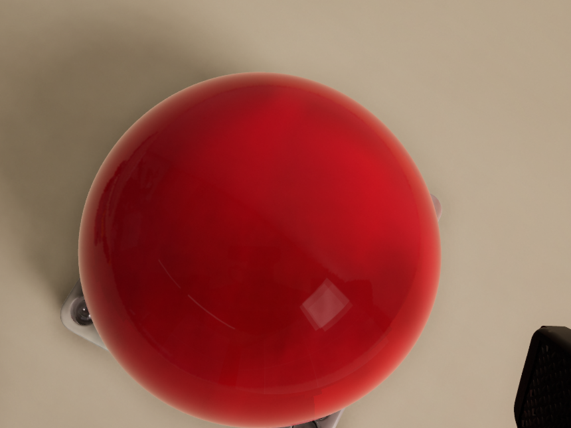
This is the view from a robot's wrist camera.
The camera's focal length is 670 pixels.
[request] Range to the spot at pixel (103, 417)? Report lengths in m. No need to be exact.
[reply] 0.20
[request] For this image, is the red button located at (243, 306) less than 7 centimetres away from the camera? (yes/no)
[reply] No
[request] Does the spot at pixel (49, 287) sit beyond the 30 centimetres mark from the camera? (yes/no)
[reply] No
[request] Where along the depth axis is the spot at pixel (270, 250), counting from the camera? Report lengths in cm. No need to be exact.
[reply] 14
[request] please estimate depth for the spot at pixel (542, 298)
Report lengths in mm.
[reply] 217
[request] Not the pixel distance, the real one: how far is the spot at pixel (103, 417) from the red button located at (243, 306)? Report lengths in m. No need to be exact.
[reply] 0.09
